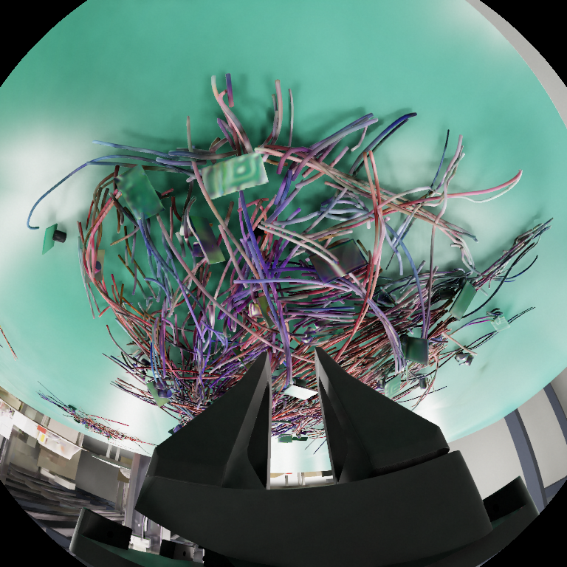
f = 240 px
[request] I want to know the distance between the gripper fingertips and the surface at (522, 193). Use cm.
[reply] 18.8 cm
[request] What is the up/down distance the TCP must travel in the tool frame to align with the surface at (322, 182)? Use cm.
[reply] Up: 8.1 cm
[request] Say the move that gets the fingers lined up with the surface at (86, 280). Use cm.
[reply] Left: 11.7 cm, up: 4.0 cm
[request] Figure out whether the surface at (322, 182) lies left or right of the hand.
[reply] Right
[request] Forward gap along the approach axis between gripper tips and the surface at (86, 280)? Use cm.
[reply] 0.8 cm
